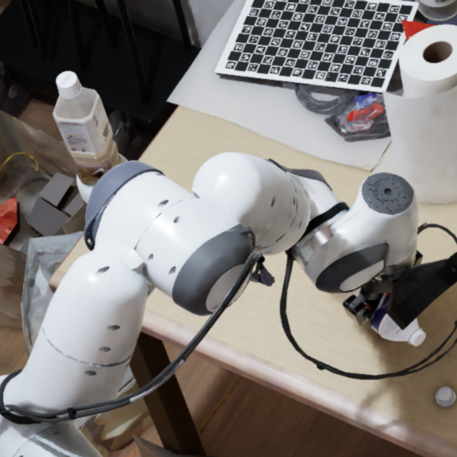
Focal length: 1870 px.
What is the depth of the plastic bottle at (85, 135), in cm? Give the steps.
Physical size ≈ 7.0 cm
Opposite edges: (65, 144), (110, 125)
Size in the image = sqrt((110 - 65)^2 + (144 - 125)^2) = 49 px
Distance = focal length * physical size / size in the image = 1870 * 7.0 / 49 = 267.1 cm
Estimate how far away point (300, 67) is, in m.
3.06
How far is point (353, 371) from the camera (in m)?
2.77
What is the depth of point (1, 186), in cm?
377.6
